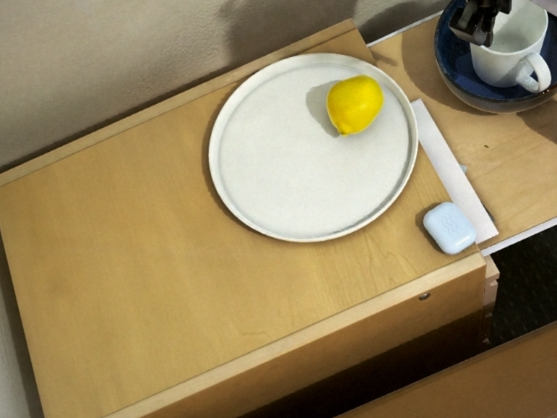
The yellow lemon at pixel (365, 92) — depth? Give it in inches. Roughly is fine. Say it as you would aloud. Thirty-seven inches.
What is the distance between pixel (81, 117) and the yellow lemon at pixel (365, 92), measured point to point? Give it in inches. Roughly is fine. Say it as you would aloud. Nineteen inches.
From where this photo was taken, how far away is pixel (199, 88)? Give it in inches. Roughly is fine. Say it as you would aloud. Forty-two inches.
What is the distance between the camera and pixel (81, 117)? Give it in inches. Roughly is fine. Say it as you would aloud. Forty-seven inches.
How far from the camera would you say pixel (266, 151) is? Give it in inches. Roughly is fine. Say it as you would aloud. Thirty-nine inches.
